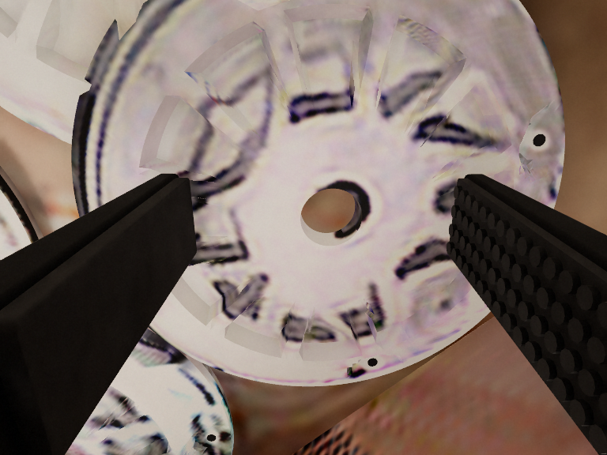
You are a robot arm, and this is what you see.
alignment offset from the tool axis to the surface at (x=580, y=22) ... Right 3 inches / up 2 inches
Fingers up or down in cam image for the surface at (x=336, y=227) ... Down
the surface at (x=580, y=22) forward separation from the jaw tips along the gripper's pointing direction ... 1 inch
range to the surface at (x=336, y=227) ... 5 inches
